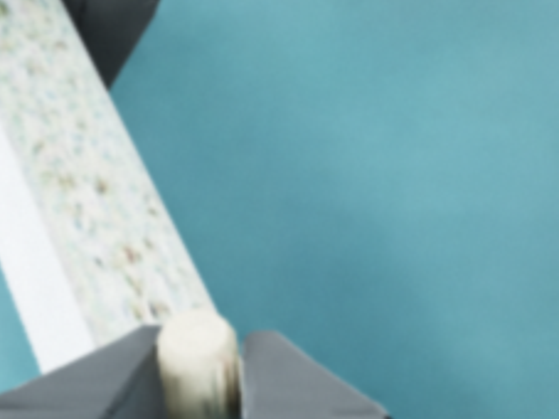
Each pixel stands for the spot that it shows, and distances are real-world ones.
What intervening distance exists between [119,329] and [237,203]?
101mm

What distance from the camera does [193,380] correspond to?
0.162 meters

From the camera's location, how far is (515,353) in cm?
26.7

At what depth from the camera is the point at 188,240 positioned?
29.0cm

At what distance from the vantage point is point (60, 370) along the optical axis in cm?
15.6

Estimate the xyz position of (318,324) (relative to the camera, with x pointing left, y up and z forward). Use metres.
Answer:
(-0.006, -0.019, 0.273)

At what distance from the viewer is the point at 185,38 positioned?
13.23 inches

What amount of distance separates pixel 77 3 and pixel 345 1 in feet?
0.327

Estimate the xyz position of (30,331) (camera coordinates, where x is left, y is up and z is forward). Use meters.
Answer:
(0.040, -0.020, 0.267)

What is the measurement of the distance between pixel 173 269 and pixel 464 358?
0.076 m

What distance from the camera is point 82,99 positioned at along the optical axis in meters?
0.232

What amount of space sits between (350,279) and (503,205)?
0.033 metres

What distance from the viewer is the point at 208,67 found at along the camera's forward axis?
328mm

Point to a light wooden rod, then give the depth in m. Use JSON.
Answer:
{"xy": [188, 336], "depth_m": 0.162}

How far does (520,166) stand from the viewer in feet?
0.994
